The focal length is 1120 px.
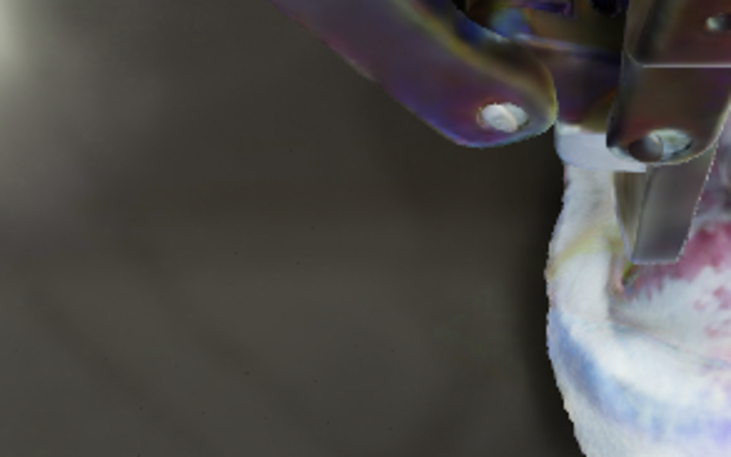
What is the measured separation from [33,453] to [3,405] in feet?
0.034

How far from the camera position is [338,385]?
7.84 inches

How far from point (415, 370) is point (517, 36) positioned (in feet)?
0.306

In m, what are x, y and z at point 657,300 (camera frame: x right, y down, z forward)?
(0.045, 0.011, 0.170)

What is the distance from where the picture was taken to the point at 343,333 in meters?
0.204

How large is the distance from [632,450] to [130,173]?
0.357 feet

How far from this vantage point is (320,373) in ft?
0.656

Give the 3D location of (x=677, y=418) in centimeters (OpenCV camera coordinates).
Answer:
(4.5, 2.7, 15.8)

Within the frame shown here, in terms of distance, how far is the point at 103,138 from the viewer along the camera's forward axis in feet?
0.728

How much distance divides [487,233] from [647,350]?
0.057 metres

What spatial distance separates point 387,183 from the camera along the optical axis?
0.715 ft

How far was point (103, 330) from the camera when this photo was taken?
0.668ft

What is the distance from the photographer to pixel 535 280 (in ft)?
0.685

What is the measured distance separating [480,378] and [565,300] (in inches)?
1.20

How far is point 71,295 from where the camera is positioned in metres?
0.207

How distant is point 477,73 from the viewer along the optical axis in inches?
4.53

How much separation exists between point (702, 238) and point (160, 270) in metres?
0.098

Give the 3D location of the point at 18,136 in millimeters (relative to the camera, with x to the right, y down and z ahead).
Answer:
(-66, -18, 222)
